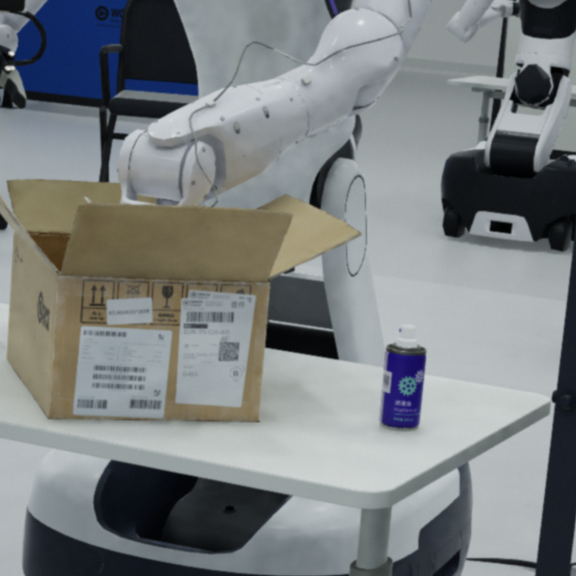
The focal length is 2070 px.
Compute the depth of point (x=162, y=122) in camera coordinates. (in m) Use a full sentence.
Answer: Measured from the camera, point (x=162, y=122) is 2.45 m away.
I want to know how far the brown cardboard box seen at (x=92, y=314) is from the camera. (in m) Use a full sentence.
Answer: The brown cardboard box seen at (x=92, y=314) is at a depth of 2.22 m.
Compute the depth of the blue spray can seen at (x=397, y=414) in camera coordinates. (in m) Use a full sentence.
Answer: From the viewpoint of this photo, the blue spray can seen at (x=397, y=414) is 2.31 m away.
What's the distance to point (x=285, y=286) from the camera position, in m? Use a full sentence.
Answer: The photo places point (x=285, y=286) at a depth of 3.34 m.
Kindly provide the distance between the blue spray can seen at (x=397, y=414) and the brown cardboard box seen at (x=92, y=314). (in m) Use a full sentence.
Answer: Measured point to point, the blue spray can seen at (x=397, y=414) and the brown cardboard box seen at (x=92, y=314) are 0.36 m apart.
